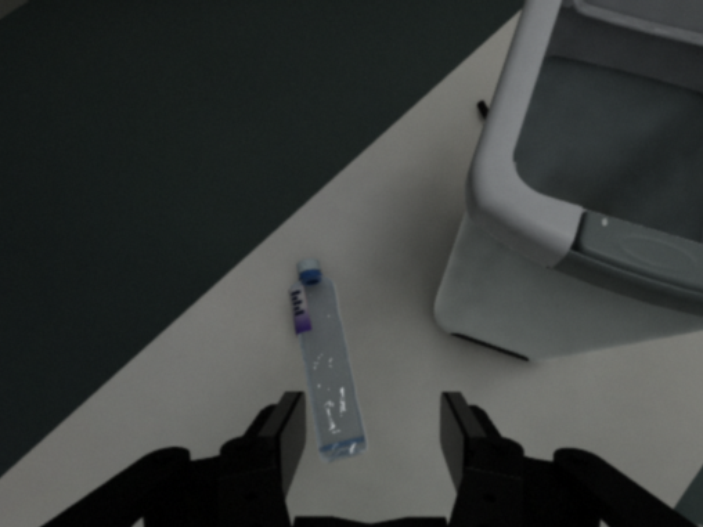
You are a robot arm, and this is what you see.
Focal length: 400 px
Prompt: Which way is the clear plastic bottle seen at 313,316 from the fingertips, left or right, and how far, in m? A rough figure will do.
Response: Best guess: 0.07 m left.

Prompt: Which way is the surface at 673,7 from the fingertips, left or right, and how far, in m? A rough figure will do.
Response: Best guess: 0.19 m right.

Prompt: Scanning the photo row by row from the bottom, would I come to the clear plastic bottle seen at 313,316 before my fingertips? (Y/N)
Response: N.

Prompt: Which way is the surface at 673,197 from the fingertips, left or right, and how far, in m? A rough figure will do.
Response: Best guess: 0.27 m right.

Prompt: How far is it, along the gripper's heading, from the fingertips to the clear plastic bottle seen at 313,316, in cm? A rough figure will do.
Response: 32 cm in the pointing direction.

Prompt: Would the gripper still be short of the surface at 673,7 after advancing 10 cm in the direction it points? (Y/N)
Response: Y

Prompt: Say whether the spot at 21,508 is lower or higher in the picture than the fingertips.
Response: In the picture, the spot at 21,508 appears lower than the fingertips.

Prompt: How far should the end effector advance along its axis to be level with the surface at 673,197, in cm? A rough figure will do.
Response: Looks like 23 cm.

